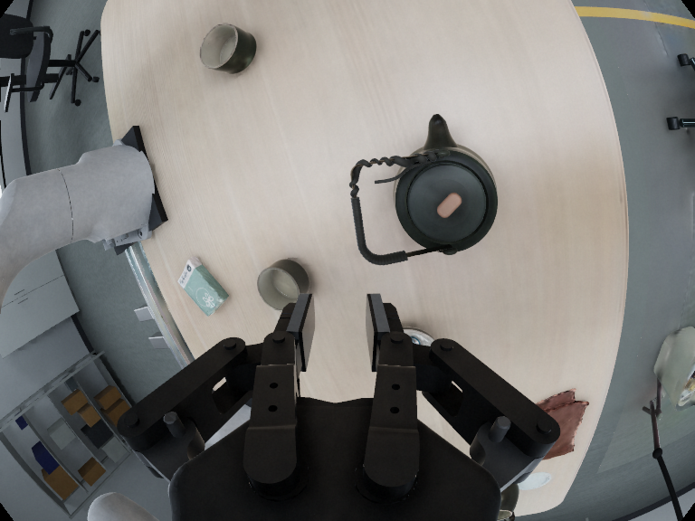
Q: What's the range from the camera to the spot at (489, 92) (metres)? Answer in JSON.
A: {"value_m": 0.221}
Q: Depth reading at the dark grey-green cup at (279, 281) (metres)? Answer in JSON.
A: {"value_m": 0.358}
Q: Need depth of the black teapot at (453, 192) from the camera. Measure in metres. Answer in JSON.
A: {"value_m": 0.203}
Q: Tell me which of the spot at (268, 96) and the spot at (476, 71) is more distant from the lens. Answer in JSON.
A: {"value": "spot at (268, 96)"}
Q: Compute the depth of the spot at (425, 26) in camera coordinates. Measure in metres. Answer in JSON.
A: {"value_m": 0.213}
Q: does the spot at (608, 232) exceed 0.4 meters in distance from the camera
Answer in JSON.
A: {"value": false}
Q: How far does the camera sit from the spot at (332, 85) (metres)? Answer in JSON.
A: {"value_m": 0.262}
